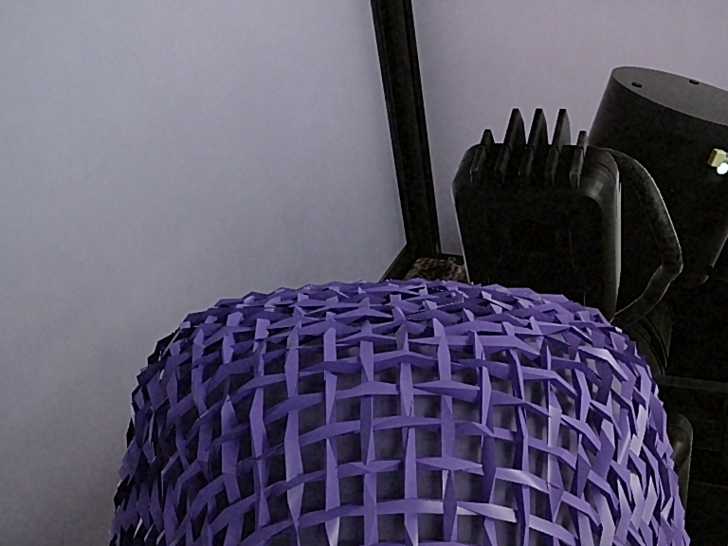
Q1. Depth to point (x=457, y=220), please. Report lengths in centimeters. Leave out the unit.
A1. 20

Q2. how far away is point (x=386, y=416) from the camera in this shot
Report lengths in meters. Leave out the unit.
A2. 0.05

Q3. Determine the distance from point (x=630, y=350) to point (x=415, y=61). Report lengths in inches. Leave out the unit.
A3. 33

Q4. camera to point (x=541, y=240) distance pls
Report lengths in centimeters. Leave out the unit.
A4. 21

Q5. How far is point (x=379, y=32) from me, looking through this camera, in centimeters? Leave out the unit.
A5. 86

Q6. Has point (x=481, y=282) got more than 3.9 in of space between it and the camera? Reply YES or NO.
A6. YES

